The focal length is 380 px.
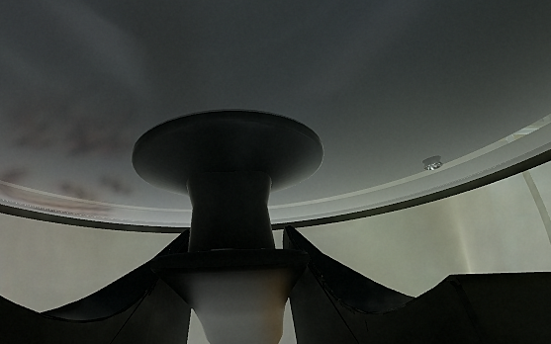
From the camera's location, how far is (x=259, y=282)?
0.092 m

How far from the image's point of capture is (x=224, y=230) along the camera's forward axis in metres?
0.111

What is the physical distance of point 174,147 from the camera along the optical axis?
10.6 centimetres

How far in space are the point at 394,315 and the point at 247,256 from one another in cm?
4.2

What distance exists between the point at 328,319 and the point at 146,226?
200mm

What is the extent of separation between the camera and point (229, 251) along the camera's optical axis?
0.086 meters

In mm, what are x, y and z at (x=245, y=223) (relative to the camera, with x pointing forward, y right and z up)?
(112, -9, -15)

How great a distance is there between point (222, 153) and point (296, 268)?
3.9cm

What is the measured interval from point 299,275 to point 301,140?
0.038m

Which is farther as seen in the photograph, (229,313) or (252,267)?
(229,313)

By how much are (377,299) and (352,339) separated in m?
0.012

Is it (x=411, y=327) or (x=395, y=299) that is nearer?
(x=411, y=327)

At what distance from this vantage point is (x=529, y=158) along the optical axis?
0.639 feet

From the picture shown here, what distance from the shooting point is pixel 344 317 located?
70 millimetres

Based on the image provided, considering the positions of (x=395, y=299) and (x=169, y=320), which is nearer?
(x=395, y=299)

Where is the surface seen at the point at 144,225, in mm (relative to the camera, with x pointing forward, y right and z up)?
(254, -90, -37)

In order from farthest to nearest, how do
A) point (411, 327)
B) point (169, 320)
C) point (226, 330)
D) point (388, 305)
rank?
point (226, 330) > point (169, 320) > point (388, 305) > point (411, 327)

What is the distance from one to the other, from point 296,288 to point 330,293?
4.3 cm

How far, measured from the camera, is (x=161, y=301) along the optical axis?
9.5 centimetres

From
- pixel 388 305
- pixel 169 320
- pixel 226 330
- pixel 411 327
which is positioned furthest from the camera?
pixel 226 330

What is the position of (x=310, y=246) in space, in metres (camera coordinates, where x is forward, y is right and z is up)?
(0.116, 0.010, -0.022)

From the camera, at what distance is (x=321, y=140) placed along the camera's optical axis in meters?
0.120

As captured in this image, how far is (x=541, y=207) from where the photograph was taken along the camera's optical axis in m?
0.282
